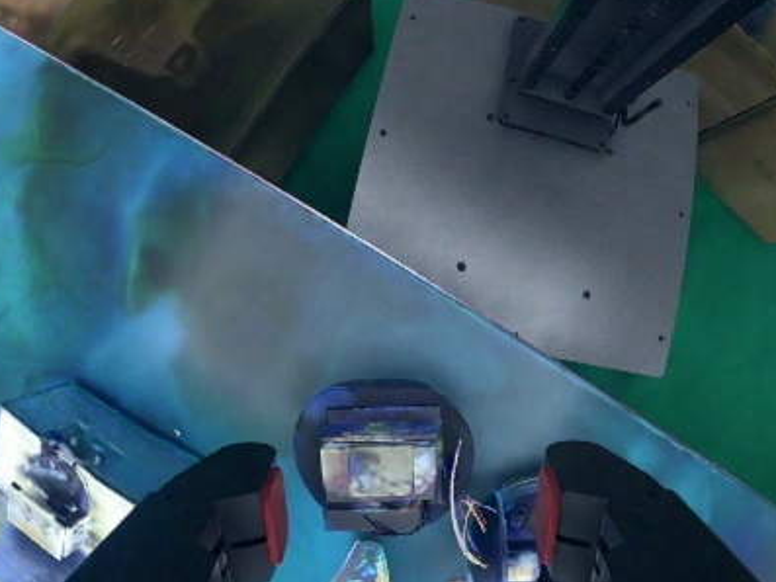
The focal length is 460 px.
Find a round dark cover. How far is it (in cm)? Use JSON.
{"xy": [350, 432], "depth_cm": 22.1}
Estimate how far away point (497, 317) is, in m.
0.628
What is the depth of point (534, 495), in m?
0.280
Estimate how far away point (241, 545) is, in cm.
13.5
